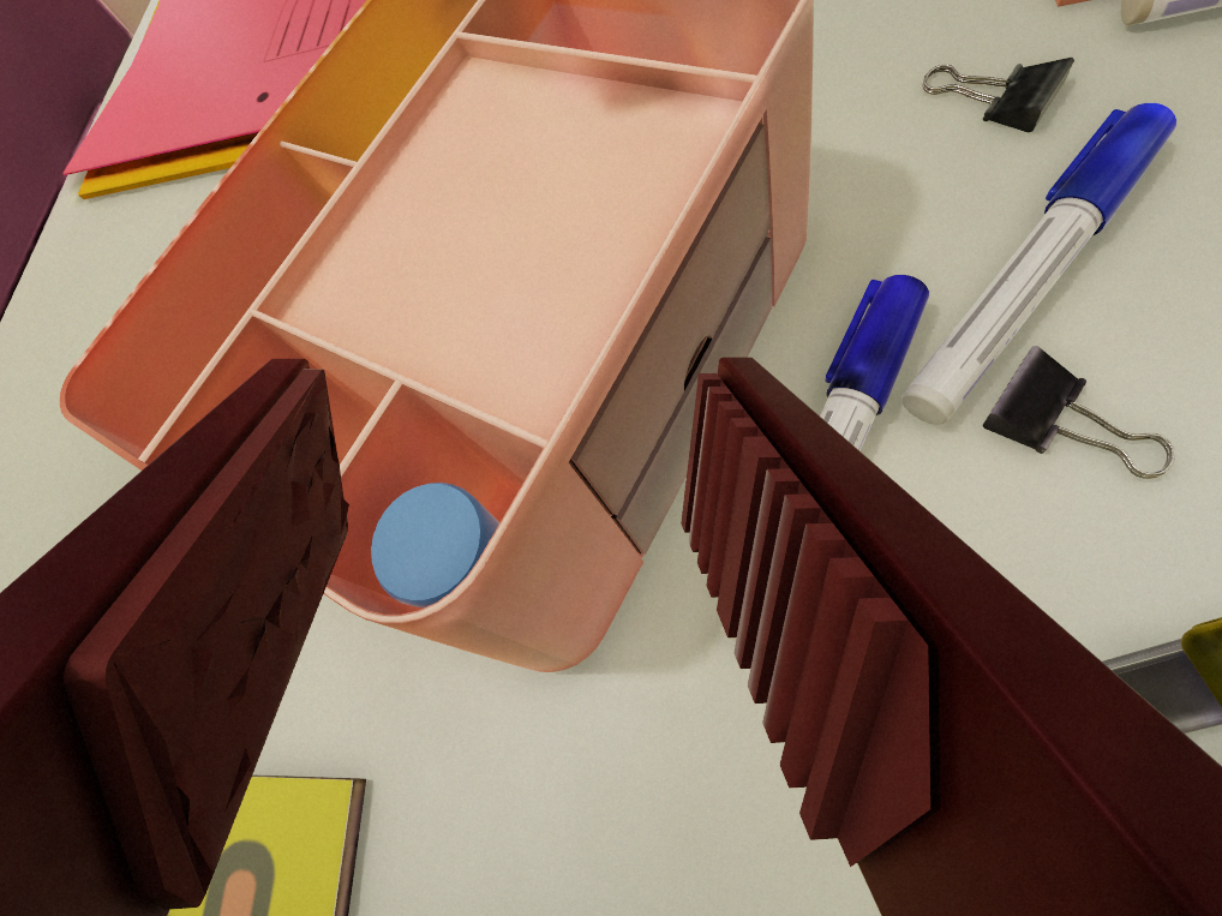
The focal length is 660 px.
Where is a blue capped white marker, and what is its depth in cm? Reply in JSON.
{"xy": [957, 364], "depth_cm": 19.4}
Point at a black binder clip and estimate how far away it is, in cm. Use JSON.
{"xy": [1014, 420], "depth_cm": 19.1}
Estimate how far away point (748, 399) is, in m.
0.066
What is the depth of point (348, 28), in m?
0.207
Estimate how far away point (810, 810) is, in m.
0.046
